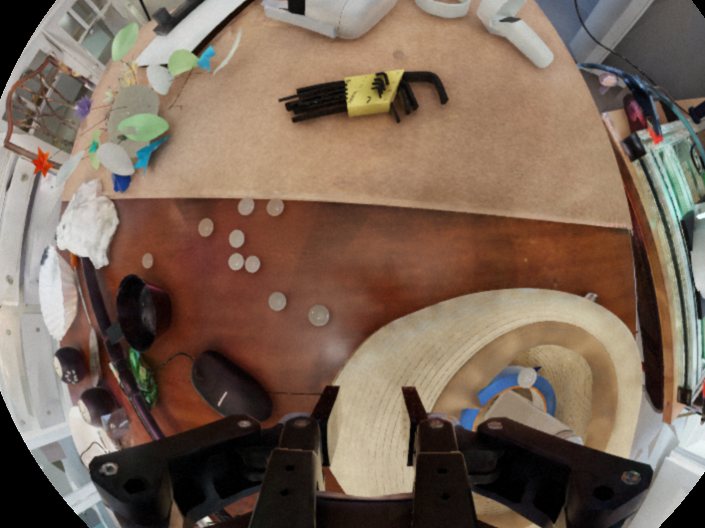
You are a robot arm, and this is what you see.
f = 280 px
1. left or right to line up w/ the small dark container near [154, 301]? Tell me briefly.
Pretty sure it's left.
2. how much do i slide the jaws over and up or down so they're lined up on the surface at [595, 179]
Answer in inches. Tell me briefly.
Roughly 11.9 inches to the right and 7.3 inches up.
3. If I wanted my jaws lined up with the surface at [554, 348], how far would I slide sideways in inches? Tell me briefly.
I'd say 7.3 inches to the right.
4. How far ahead along the tool axis is the small dark container near [154, 301] from the TCP in inches? Tell me briefly.
Around 4.3 inches to go.
5. How much more forward travel do the fingers need to be level with the surface at [595, 179] in inches? Tell me briefly.
Approx. 5.6 inches.
6. How far up or down in the gripper frame must the TCP shift to be aligned with the small dark container near [154, 301] in inches? Tell me briefly.
That's 1.2 inches up, gripper frame.
